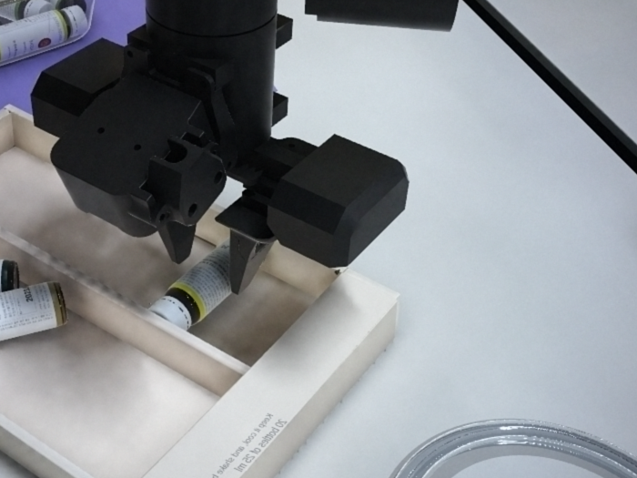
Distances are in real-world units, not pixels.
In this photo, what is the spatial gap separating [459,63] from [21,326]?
401 millimetres

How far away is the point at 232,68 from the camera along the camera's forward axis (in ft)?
1.418

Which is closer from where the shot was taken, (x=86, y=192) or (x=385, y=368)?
(x=86, y=192)

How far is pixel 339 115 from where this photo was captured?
70.4cm

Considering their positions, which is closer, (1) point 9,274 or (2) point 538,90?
(1) point 9,274

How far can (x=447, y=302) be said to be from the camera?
0.568 meters

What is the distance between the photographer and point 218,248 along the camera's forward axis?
1.812ft

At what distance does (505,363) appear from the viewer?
53.6 cm

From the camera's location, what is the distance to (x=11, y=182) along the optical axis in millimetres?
621

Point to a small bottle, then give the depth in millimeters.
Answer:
(205, 290), 528 millimeters

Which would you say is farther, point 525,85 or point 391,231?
point 525,85

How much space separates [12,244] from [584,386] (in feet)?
1.006

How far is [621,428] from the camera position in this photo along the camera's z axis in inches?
20.03

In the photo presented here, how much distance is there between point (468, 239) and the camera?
0.612m

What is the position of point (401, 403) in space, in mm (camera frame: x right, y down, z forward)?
(41, 81, 510)

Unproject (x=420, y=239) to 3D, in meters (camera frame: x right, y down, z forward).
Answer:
(0.060, 0.000, 0.609)

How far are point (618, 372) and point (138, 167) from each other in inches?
10.84

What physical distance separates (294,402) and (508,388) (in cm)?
11.9
